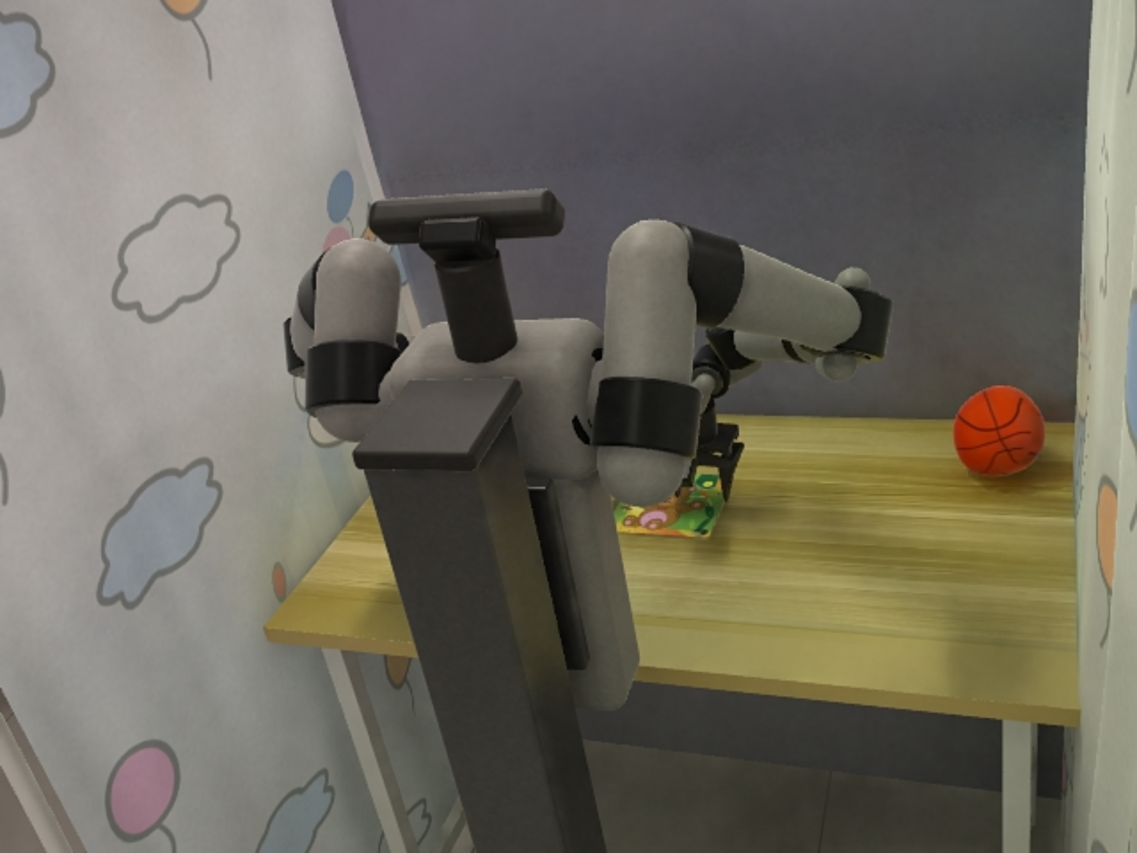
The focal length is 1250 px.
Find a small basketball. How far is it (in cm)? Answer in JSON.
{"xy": [981, 445], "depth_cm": 161.5}
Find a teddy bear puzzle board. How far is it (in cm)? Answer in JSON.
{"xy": [645, 530], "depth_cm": 169.3}
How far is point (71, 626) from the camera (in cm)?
132.7
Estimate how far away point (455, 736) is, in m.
1.181
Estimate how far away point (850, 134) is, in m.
1.650
